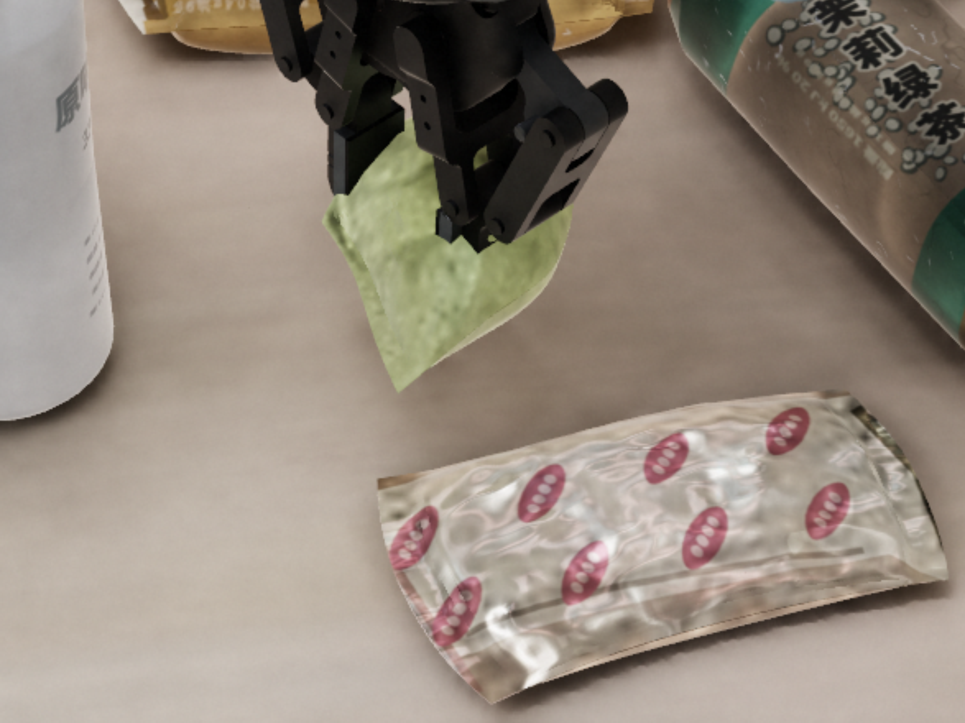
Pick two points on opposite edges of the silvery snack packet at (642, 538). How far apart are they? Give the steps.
Real size ≈ 15.7 cm
Edges: (406, 598), (913, 471)
Size in the image = √((913 − 406)² + (598 − 471)²) = 523 px
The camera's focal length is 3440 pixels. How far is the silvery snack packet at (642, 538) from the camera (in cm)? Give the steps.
Depth = focal length × real size / size in the image = 3440 × 15.7 / 523 = 103.3 cm
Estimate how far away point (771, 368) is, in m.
1.064
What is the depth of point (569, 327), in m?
1.071
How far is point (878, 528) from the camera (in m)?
0.996
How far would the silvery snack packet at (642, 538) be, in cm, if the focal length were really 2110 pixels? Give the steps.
Depth = focal length × real size / size in the image = 2110 × 15.7 / 523 = 63.3 cm
